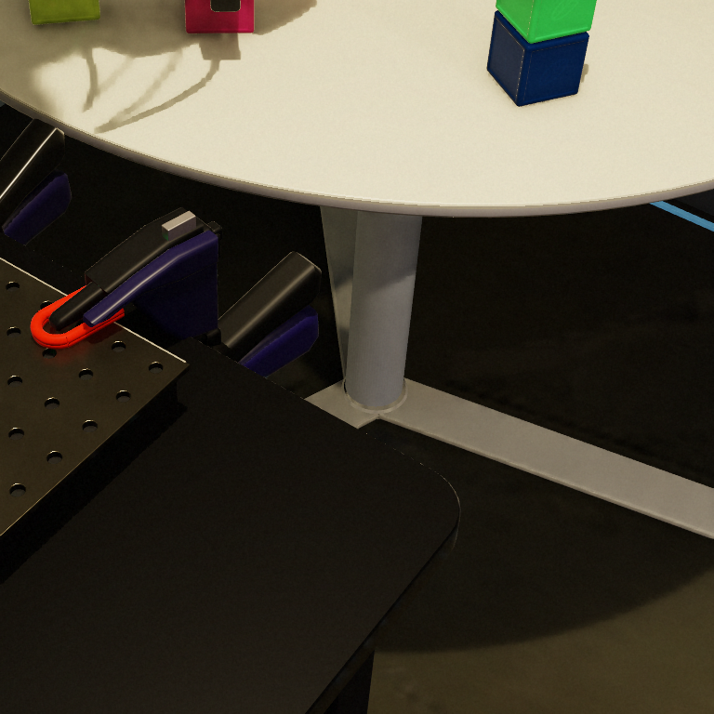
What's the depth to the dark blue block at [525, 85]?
1.00 meters

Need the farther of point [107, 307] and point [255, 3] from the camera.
Point [255, 3]

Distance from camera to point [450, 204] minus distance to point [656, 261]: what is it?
-1.06 meters

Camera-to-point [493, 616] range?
1.55 meters

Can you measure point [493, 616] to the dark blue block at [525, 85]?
0.74 meters

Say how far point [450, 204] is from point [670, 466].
0.89 meters

